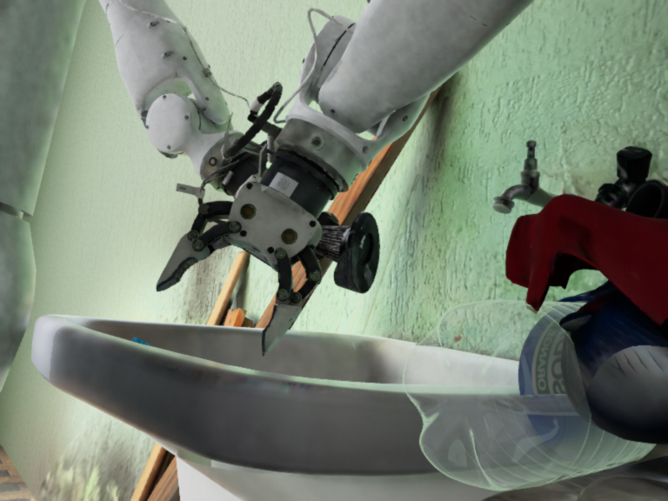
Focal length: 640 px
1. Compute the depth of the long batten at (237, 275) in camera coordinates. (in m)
1.293 m
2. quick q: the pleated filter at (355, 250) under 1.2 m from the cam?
yes
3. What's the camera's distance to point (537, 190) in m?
0.664 m
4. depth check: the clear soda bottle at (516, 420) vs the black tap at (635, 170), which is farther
the black tap
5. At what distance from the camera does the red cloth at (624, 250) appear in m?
0.292 m
